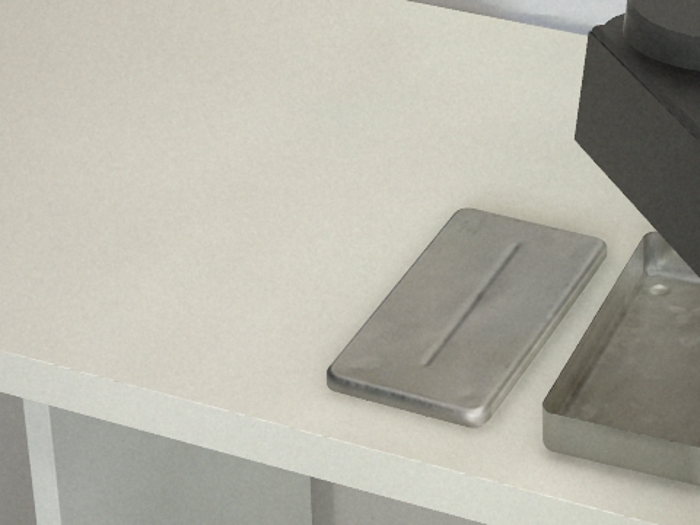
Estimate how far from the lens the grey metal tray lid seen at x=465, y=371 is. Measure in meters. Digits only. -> 1.63
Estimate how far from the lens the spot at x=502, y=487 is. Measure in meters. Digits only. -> 1.56
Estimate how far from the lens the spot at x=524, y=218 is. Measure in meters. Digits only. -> 1.78
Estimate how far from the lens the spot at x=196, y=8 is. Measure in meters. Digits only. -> 2.03
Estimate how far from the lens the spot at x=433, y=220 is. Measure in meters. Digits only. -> 1.78
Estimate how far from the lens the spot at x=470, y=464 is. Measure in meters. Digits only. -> 1.57
